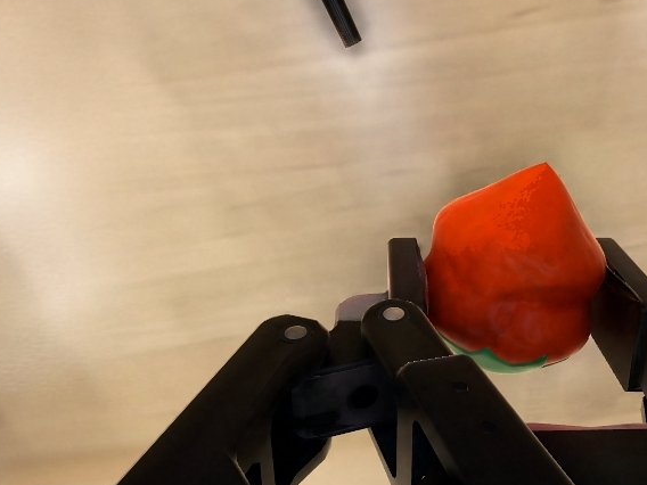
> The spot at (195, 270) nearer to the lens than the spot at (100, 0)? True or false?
false
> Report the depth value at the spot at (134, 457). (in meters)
0.234 m
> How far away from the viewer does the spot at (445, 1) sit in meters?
0.161 m
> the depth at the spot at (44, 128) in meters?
0.183 m
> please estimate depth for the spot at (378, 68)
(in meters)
0.170 m
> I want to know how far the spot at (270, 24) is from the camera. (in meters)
0.167 m
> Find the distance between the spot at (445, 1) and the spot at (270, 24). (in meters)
0.046 m
